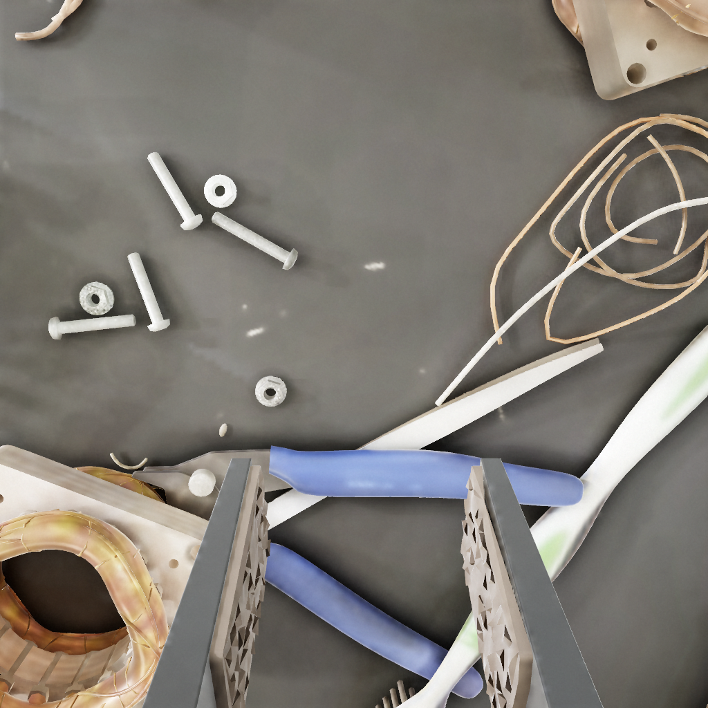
is the screw seen at (57, 326) further away than 5 inches from cam
Yes or no?

yes

is the thin wire strand seen at (524, 231) further away than 4.3 inches from cam
Yes or no?

yes

is the metal tweezers seen at (434, 429) further away than 16 inches from cam
Yes or no?

no

is the long thin strand seen at (513, 319) further away than 18 inches from cam
Yes or no?

no

